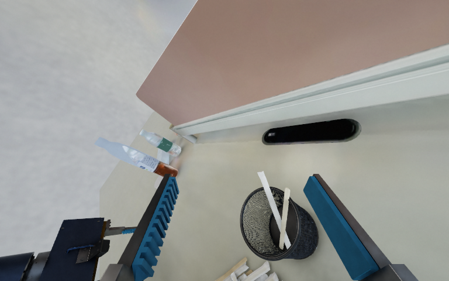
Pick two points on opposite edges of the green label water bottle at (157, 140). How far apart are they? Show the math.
Physical size: about 18.9 cm
Edge pixels: (145, 134), (180, 152)
Size in pixels = sqrt((180 - 145)^2 + (152 - 134)^2) = 39 px
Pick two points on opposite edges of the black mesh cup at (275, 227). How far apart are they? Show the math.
Physical size: about 12.4 cm
Edge pixels: (240, 215), (318, 243)
Size in pixels = sqrt((318 - 240)^2 + (243 - 215)^2) = 83 px
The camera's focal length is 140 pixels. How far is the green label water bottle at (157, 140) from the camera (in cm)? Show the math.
Depth = focal length * physical size / size in pixels = 140 * 18.9 / 39 = 67.8 cm
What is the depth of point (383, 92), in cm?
18.2
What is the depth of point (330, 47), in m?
0.175
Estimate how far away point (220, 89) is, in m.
0.316
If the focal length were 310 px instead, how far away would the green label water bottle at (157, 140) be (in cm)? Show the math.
Depth = focal length * physical size / size in pixels = 310 * 18.9 / 39 = 150.2 cm
